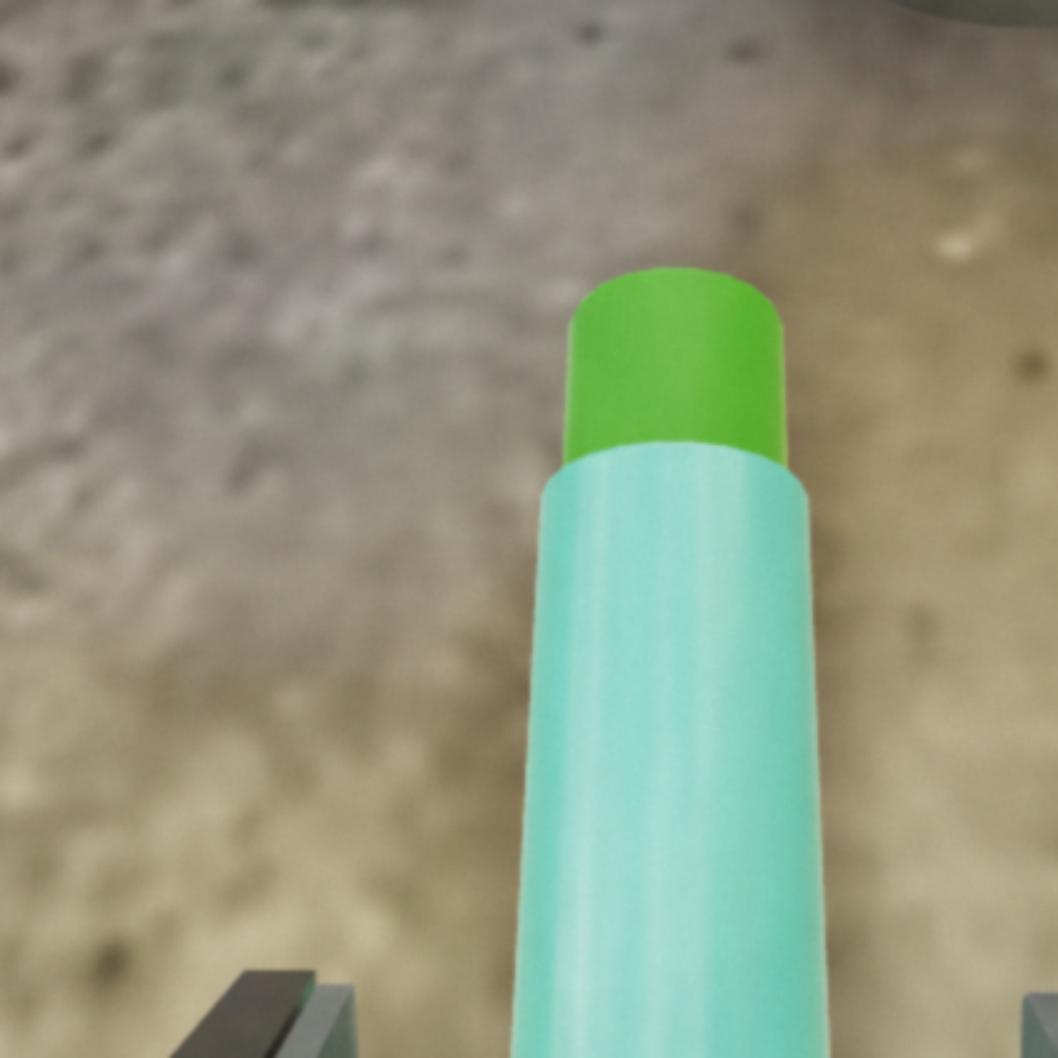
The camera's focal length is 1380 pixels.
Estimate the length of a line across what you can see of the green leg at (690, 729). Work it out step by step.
Real span ≈ 2.3 cm
Edge pixels: (528, 729), (817, 729)
Span in pixels = 817 - 528 = 289 px
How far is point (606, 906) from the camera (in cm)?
9.6
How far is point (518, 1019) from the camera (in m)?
0.099
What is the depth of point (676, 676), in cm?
10.2
